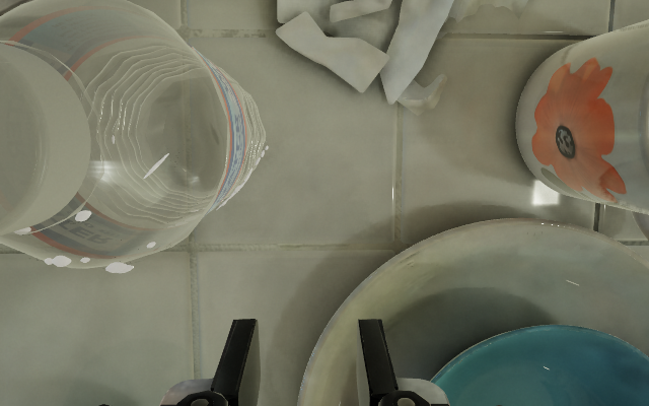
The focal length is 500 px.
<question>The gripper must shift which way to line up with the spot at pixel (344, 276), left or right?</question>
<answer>Right.</answer>
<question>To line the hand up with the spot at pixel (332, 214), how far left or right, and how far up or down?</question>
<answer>Right: 0.8 cm, up: 0.3 cm.</answer>
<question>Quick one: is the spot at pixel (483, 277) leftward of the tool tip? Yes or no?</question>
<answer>No.</answer>
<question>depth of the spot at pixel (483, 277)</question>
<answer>26.9 cm.</answer>
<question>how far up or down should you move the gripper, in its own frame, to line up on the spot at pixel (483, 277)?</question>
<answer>Down: 2.9 cm.</answer>
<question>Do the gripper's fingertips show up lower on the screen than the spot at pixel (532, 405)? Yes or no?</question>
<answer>No.</answer>
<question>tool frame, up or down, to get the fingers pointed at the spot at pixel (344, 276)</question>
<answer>Down.</answer>
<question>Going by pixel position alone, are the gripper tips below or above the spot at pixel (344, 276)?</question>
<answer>Below.</answer>
